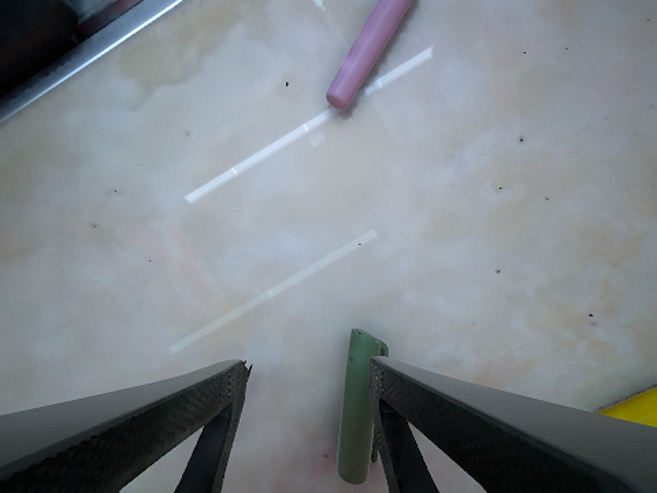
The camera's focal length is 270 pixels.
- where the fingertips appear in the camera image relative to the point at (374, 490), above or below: Above
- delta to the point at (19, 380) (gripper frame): Left by 13.3 cm; down by 2.2 cm; forward by 3.7 cm
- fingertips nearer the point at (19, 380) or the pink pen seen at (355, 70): The pink pen seen at (355, 70)
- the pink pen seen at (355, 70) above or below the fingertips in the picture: Above
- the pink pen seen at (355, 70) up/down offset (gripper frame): Up by 10.8 cm
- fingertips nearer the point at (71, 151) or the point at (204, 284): The point at (204, 284)
